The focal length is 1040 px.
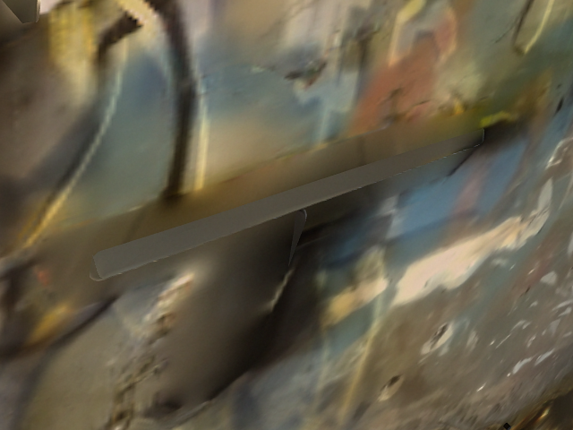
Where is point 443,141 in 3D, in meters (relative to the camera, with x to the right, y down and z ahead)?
(0.105, -0.049, 0.696)

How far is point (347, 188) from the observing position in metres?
0.655

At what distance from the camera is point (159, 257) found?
583 millimetres

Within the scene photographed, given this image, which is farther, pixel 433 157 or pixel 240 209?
pixel 433 157

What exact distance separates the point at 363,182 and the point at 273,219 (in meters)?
0.068

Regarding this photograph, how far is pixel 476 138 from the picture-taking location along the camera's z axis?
715mm

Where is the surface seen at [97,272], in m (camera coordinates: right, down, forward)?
(-0.102, 0.031, 0.563)

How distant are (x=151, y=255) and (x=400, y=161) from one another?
18.7 centimetres

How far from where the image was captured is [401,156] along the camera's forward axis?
0.676 m

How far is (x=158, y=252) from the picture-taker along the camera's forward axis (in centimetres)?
58.1

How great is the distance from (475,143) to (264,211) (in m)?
0.179

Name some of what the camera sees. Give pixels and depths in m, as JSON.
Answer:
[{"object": "long narrow strip", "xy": [338, 186], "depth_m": 0.650}]

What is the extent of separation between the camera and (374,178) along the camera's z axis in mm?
667

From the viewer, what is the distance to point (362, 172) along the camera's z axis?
25.94 inches

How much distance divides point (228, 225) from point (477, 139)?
206 millimetres

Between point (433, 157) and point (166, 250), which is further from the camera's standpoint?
point (433, 157)

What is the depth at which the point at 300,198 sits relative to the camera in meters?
0.634

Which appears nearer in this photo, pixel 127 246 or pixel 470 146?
pixel 127 246
